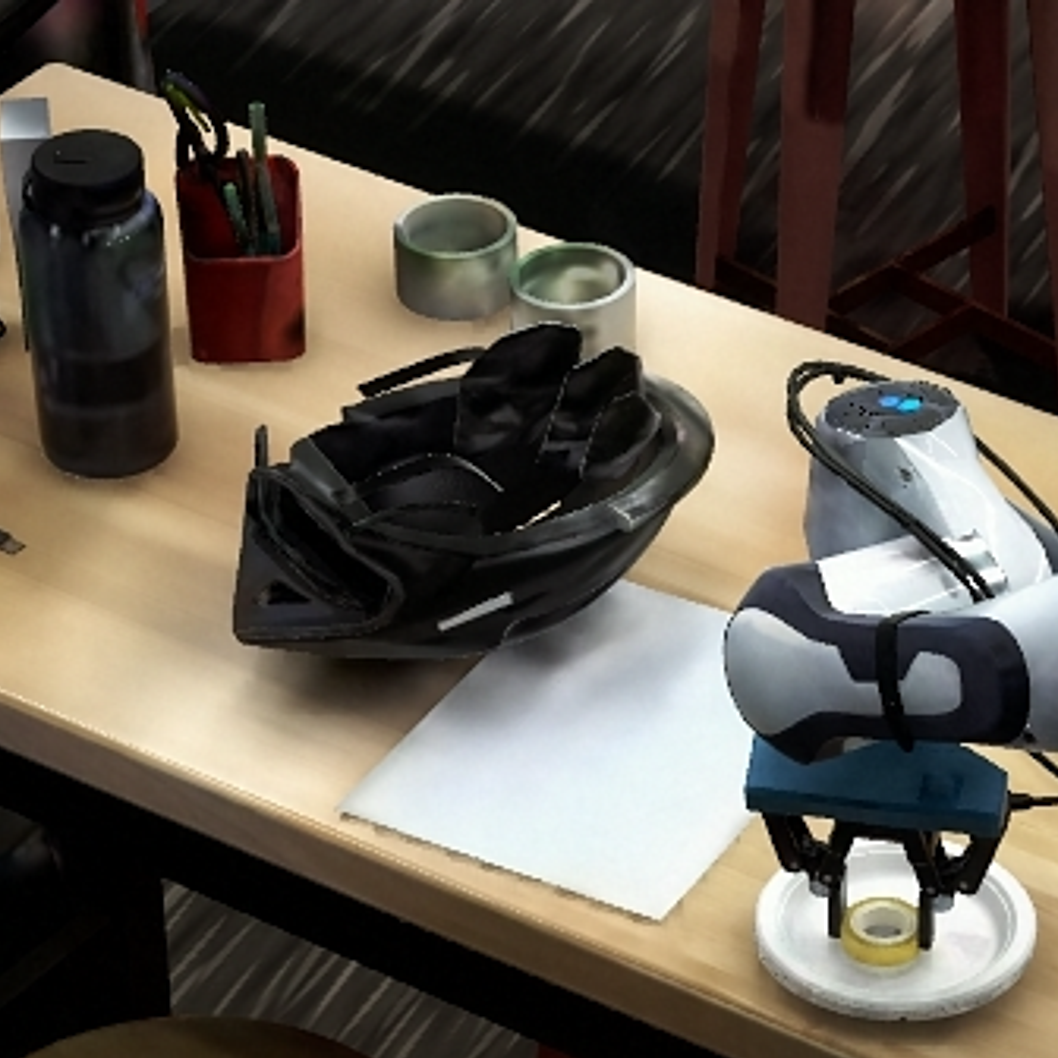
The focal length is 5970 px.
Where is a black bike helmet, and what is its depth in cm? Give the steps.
Position in the image: (445, 480)
Endpoints: (236, 579), (711, 421)
Span in the image = sqrt((711 - 236)^2 + (579 - 421)^2) = 501 px
Physical span ≈ 29.9 cm
Depth = focal length * physical span / span in the image = 5970 * 29.9 / 501 = 356.3 cm
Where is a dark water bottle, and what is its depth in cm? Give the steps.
Position in the image: (92, 414)
Endpoints: (82, 129), (112, 481)
Span in the image = sqrt((112 - 82)^2 + (481 - 129)^2) = 353 px
Physical span ≈ 22.2 cm
Depth = focal length * physical span / span in the image = 5970 * 22.2 / 353 = 375.5 cm
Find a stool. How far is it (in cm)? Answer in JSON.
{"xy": [817, 48], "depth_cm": 500.3}
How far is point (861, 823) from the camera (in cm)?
321.9
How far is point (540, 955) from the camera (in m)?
3.342
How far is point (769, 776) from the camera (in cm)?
310.7
